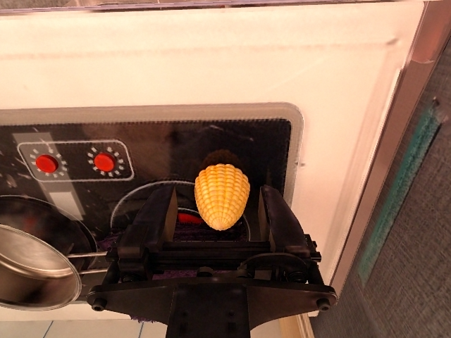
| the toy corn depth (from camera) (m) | 0.144 |
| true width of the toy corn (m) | 0.032 |
